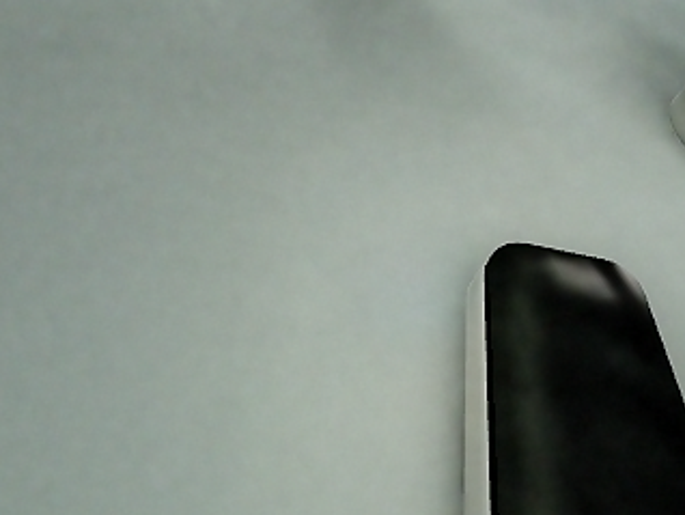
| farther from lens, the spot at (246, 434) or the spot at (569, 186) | The spot at (569, 186). |
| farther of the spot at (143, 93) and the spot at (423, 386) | The spot at (143, 93). |
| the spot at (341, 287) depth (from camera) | 10 centimetres. |
